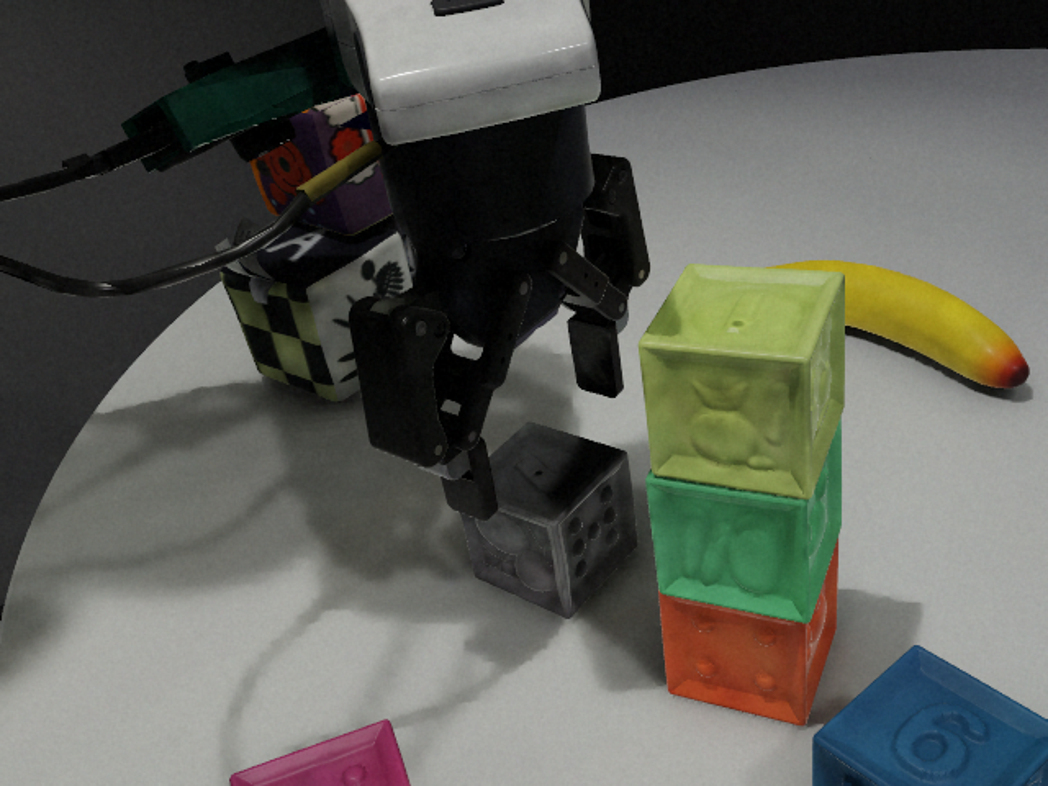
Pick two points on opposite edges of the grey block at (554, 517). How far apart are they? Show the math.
Actual span ≈ 7.4 cm
Opposite edges: (519, 595), (589, 440)
Span in the image = √((589 − 519)² + (595 − 440)²) = 170 px
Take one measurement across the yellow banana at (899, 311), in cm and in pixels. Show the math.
Actual span ≈ 3.5 cm
Opposite edges: (888, 338), (915, 277)
Span in the image = √((915 − 888)² + (338 − 277)²) = 67 px
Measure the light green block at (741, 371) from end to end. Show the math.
Actual span ≈ 7.3 cm
Opposite edges: (735, 487), (747, 267)
Span in the image = √((747 − 735)² + (487 − 267)²) = 220 px
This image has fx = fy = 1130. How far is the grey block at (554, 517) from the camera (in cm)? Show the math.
Depth = focal length × actual span / span in the image = 1130 × 7.4 / 170 = 49.2 cm
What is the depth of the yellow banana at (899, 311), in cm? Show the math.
Depth = focal length × actual span / span in the image = 1130 × 3.5 / 67 = 59.0 cm
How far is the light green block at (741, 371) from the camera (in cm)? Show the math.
Depth = focal length × actual span / span in the image = 1130 × 7.3 / 220 = 37.5 cm
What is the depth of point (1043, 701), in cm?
40.8
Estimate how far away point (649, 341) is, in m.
0.346
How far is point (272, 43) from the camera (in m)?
1.708
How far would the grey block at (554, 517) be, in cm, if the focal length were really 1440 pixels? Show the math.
Depth = focal length × actual span / span in the image = 1440 × 7.4 / 170 = 62.7 cm
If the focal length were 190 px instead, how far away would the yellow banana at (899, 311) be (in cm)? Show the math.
Depth = focal length × actual span / span in the image = 190 × 3.5 / 67 = 9.9 cm
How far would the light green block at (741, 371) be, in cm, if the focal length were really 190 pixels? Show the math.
Depth = focal length × actual span / span in the image = 190 × 7.3 / 220 = 6.3 cm
